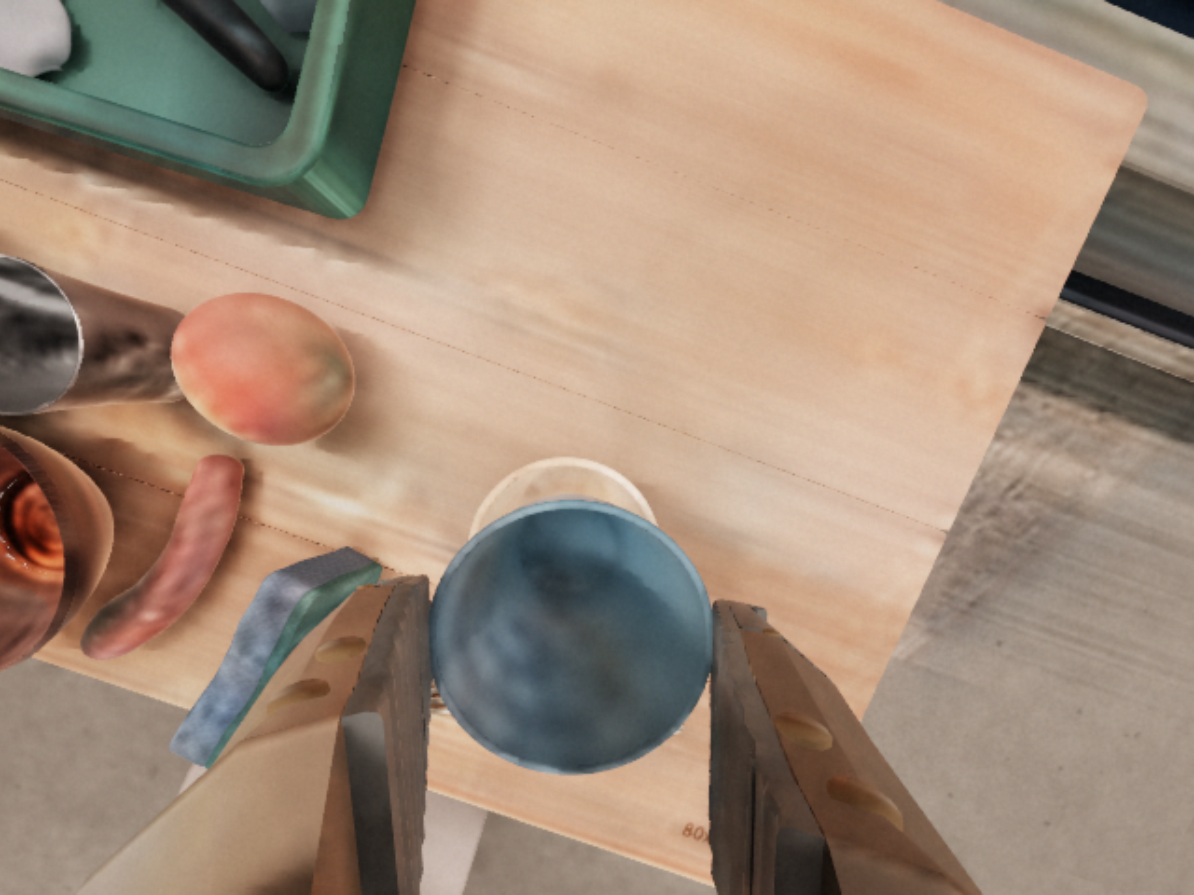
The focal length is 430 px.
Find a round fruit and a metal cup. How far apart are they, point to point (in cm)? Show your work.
Round fruit: pixel (258, 375), depth ≈ 20.1 cm
Metal cup: pixel (73, 349), depth ≈ 24.8 cm
Offset in the image plane ≈ 14.3 cm
Depth offset = 24.8 − 20.1 = 4.7 cm
Total distance = √(offset in the image plane² + depth offset²) = √(14.3² + 4.7²) = 15.1 cm
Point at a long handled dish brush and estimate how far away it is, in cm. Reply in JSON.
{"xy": [267, 62], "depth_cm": 23.8}
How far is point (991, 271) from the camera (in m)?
0.272
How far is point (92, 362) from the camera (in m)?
0.202
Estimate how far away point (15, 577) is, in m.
0.278
